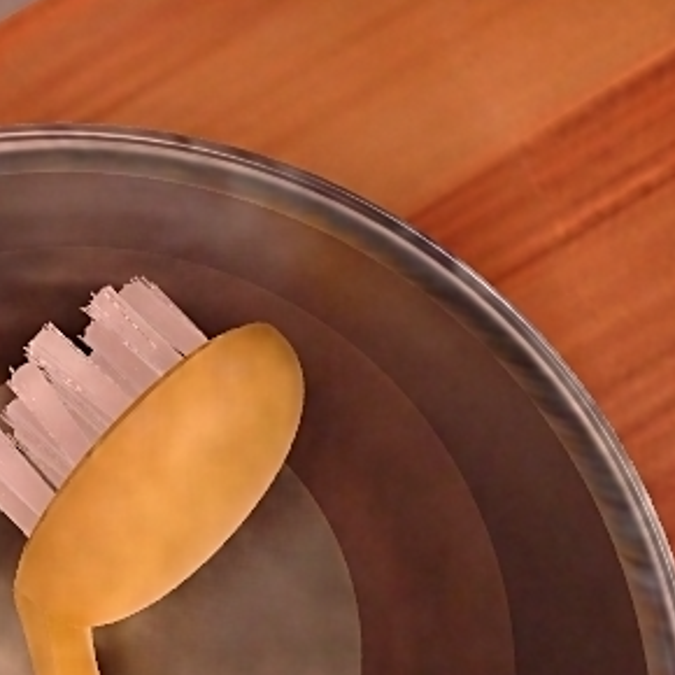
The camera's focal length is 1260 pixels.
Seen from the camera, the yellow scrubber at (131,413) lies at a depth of 4.6 inches.
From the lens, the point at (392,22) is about 6.5 inches away.
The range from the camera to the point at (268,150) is 6.4 inches.
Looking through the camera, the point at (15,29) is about 6.2 inches away.
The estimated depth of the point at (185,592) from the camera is 6.2 inches.
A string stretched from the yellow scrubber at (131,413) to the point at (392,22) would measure 2.8 inches.
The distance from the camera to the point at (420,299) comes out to 4.7 inches.
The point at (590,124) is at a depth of 6.6 inches.
